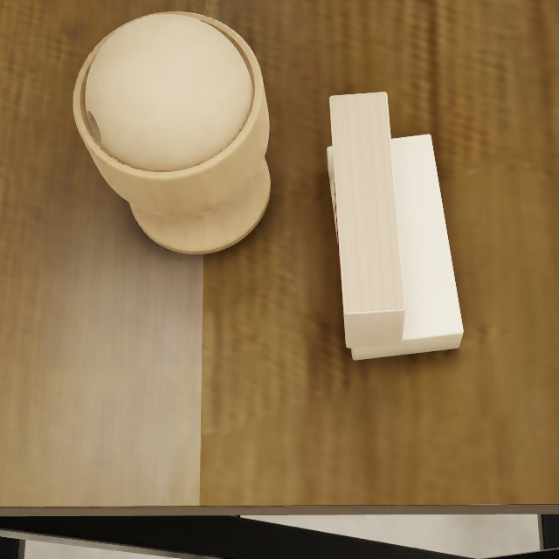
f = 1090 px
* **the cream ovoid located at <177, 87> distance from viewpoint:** 25.3 cm
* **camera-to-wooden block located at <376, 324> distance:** 27.1 cm
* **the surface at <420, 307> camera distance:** 29.3 cm
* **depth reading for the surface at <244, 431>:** 30.1 cm
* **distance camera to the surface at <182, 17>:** 26.5 cm
